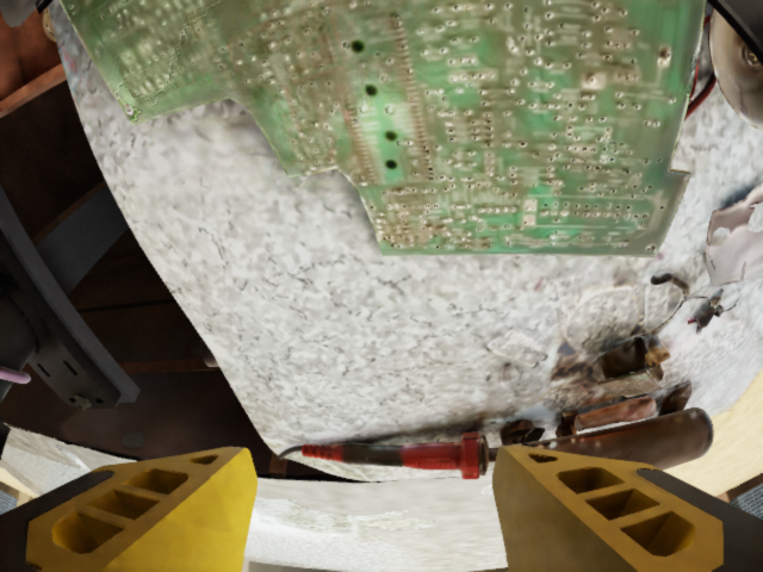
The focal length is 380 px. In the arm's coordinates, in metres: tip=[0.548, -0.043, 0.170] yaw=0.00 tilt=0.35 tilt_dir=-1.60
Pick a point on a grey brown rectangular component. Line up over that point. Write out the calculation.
Grey brown rectangular component: at (622, 359)
Spot straight below the gripper: (377, 261)
Gap right in the picture ≈ 0.140 m
Gap up in the picture ≈ -0.058 m
Picture right, in the arm's axes = (cos(yaw), sin(yaw)) = (cos(0.00), sin(0.00)) = (1.000, 0.000)
Picture up, in the arm's axes = (-sin(yaw), cos(yaw)) = (0.000, 1.000)
Move = gap right * picture right + gap up * picture up = 0.140 * (1.000, 0.000) + (-0.058) * (0.000, 1.000) = (0.140, -0.058) m
New position = tip + move = (0.548, -0.043) + (0.140, -0.058) = (0.688, -0.101) m
Length of the move = sqrt(0.140^2 + (-0.058)^2) = 0.152 m
Already lined up (within 0.02 m)? 0.152 >= 0.02, so no
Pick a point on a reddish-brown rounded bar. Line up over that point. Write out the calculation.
Reddish-brown rounded bar: at (633, 409)
Spot straight below the gripper: (377, 261)
Gap right in the picture ≈ 0.178 m
Gap up in the picture ≈ -0.113 m
Picture right, in the arm's axes = (cos(yaw), sin(yaw)) = (cos(0.00), sin(0.00)) = (1.000, 0.000)
Picture up, in the arm's axes = (-sin(yaw), cos(yaw)) = (0.000, 1.000)
Move = gap right * picture right + gap up * picture up = 0.178 * (1.000, 0.000) + (-0.113) * (0.000, 1.000) = (0.178, -0.113) m
New position = tip + move = (0.548, -0.043) + (0.178, -0.113) = (0.726, -0.156) m
Length of the move = sqrt(0.178^2 + (-0.113)^2) = 0.211 m
Already lined up (within 0.02 m)? 0.211 >= 0.02, so no
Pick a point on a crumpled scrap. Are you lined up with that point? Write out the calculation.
Crumpled scrap: at (738, 266)
Spot straight below the gripper: (377, 261)
Gap right in the picture ≈ 0.204 m
Gap up in the picture ≈ 0.007 m
Picture right, in the arm's axes = (cos(yaw), sin(yaw)) = (cos(0.00), sin(0.00)) = (1.000, 0.000)
Picture up, in the arm's axes = (-sin(yaw), cos(yaw)) = (0.000, 1.000)
Move = gap right * picture right + gap up * picture up = 0.204 * (1.000, 0.000) + 0.007 * (0.000, 1.000) = (0.204, 0.007) m
New position = tip + move = (0.548, -0.043) + (0.204, 0.007) = (0.752, -0.036) m
Length of the move = sqrt(0.204^2 + 0.007^2) = 0.204 m
Lined up (within 0.02 m)? 0.204 >= 0.02, so no
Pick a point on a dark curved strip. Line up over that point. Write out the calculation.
Dark curved strip: at (672, 278)
Spot straight below the gripper: (377, 261)
Gap right in the picture ≈ 0.152 m
Gap up in the picture ≈ -0.004 m
Picture right, in the arm's axes = (cos(yaw), sin(yaw)) = (cos(0.00), sin(0.00)) = (1.000, 0.000)
Picture up, in the arm's axes = (-sin(yaw), cos(yaw)) = (0.000, 1.000)
Move = gap right * picture right + gap up * picture up = 0.152 * (1.000, 0.000) + (-0.004) * (0.000, 1.000) = (0.152, -0.004) m
New position = tip + move = (0.548, -0.043) + (0.152, -0.004) = (0.700, -0.047) m
Length of the move = sqrt(0.152^2 + (-0.004)^2) = 0.152 m
Already lined up (within 0.02 m)? 0.152 >= 0.02, so no
